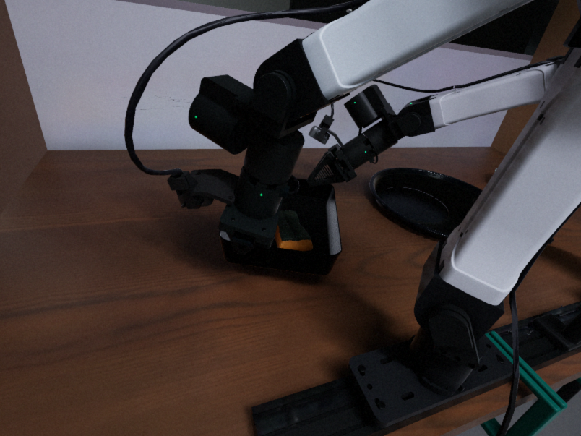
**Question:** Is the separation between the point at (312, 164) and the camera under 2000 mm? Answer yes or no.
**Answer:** yes

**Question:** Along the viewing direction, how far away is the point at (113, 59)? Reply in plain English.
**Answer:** 722 mm from the camera.

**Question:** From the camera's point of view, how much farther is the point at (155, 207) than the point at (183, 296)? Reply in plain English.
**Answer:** I'd say 173 mm.

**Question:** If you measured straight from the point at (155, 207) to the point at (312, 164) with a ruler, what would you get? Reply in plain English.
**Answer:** Estimated: 467 mm.

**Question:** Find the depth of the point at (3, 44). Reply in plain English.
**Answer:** I'd say 598 mm.

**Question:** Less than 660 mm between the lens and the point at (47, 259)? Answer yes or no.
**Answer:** yes

